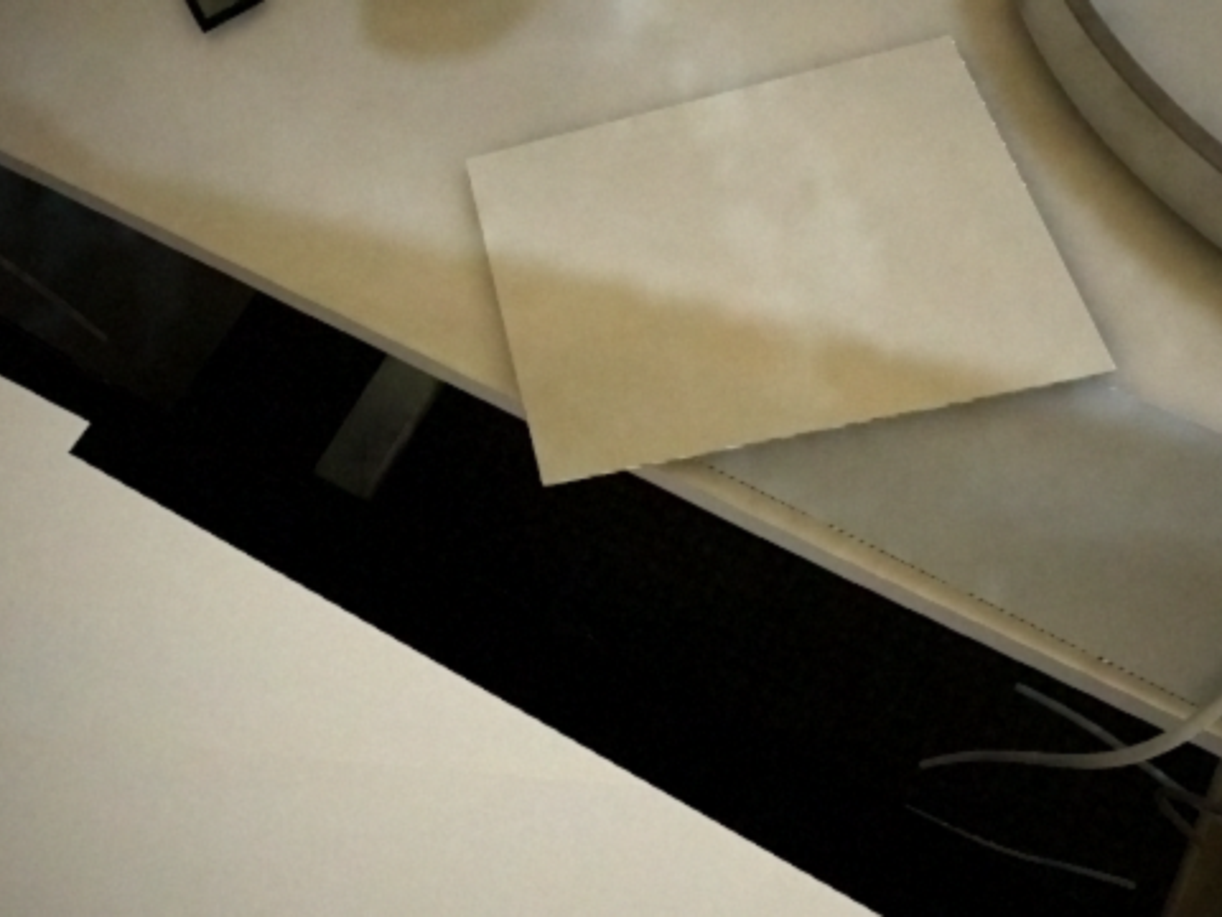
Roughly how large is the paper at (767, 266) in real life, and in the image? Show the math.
Real size ≈ 14.7 cm
Edges: (506, 329), (1033, 203)
Size in pixels = √((1033 − 506)² + (329 − 203)²) = 542 px
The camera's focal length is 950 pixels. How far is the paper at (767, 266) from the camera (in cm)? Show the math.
Distance from the camera = focal length × real size / size in pixels = 950 × 14.7 / 542 = 25.8 cm
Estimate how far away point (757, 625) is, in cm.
115.3
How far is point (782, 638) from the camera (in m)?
1.145
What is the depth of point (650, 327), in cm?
25.5
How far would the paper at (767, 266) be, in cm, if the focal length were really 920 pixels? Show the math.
Distance from the camera = focal length × real size / size in pixels = 920 × 14.7 / 542 = 25.0 cm
